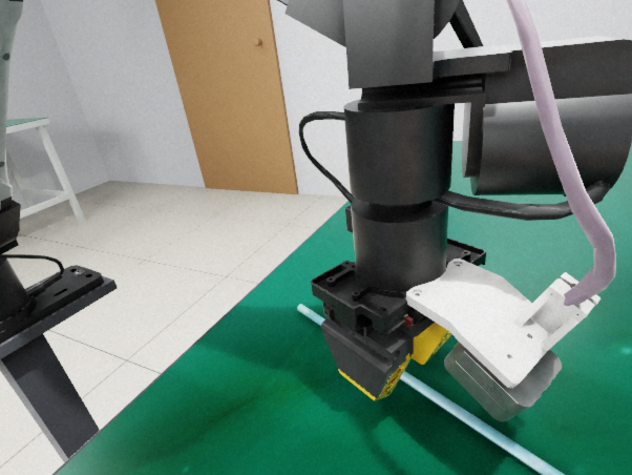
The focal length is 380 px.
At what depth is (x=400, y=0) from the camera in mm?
149

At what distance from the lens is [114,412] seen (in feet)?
4.09

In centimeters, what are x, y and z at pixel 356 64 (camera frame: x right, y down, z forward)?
(1.7, -7.3, 16.3)

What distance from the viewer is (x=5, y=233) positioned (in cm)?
36.4

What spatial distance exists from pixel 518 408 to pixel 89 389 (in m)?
1.54

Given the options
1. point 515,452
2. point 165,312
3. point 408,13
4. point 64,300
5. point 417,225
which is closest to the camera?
point 408,13

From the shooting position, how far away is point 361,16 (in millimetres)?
155

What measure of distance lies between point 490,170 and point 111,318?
6.154 feet

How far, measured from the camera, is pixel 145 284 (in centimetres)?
195.5

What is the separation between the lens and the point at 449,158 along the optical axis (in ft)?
0.66

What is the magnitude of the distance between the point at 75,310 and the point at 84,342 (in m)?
1.40

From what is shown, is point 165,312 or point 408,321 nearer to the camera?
point 408,321

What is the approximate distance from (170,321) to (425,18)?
67.08 inches

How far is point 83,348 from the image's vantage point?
5.117 ft

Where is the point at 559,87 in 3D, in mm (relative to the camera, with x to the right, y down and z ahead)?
(105, -65, 167)

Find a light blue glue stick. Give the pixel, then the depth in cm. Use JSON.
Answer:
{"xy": [415, 384], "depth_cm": 28.1}

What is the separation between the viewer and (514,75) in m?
0.17

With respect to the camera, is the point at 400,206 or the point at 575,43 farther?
the point at 400,206
